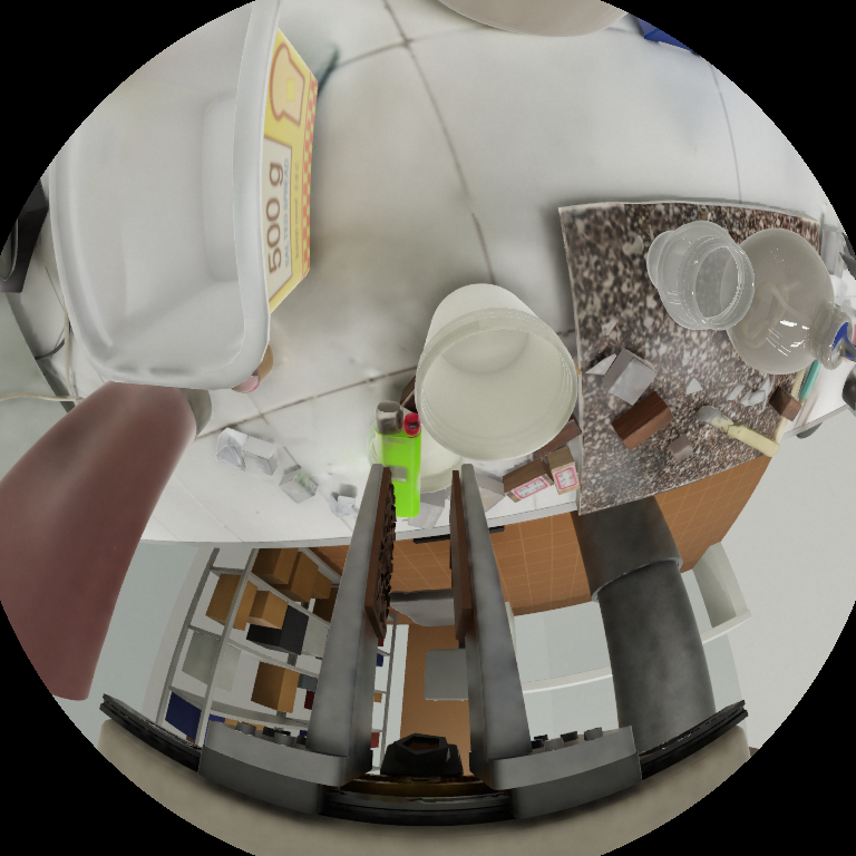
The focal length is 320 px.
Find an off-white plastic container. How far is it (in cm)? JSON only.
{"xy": [518, 397], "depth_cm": 13.8}
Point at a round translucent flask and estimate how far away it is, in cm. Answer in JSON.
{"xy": [775, 348], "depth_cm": 7.7}
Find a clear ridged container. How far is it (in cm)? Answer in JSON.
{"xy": [708, 283], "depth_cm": 9.5}
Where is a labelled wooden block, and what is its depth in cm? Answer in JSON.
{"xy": [567, 469], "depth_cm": 18.5}
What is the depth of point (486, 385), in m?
0.155
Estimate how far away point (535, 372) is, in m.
0.134
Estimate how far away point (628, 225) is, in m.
0.097
